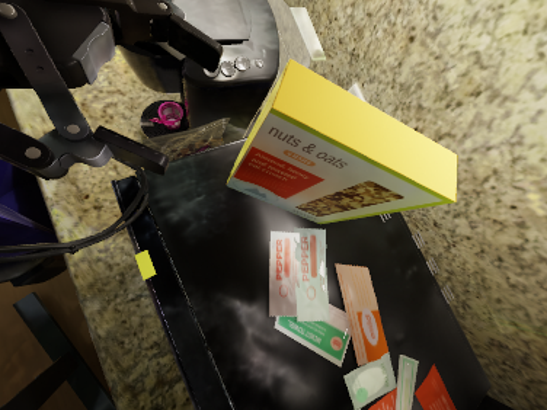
The image puts the packet at (405,404) at a depth of 11 inches.
Point (73,70) appears at a camera distance of 4 inches.
Relative to the camera, point (329,252) sits at a depth of 12 inches.
Of point (371,195) and point (376,162), the more distant from the viewpoint is point (371,195).
Point (146,19) has a depth from the camera of 5 inches.
Between point (253,143) and point (393,295), the more distant from the lens is point (393,295).
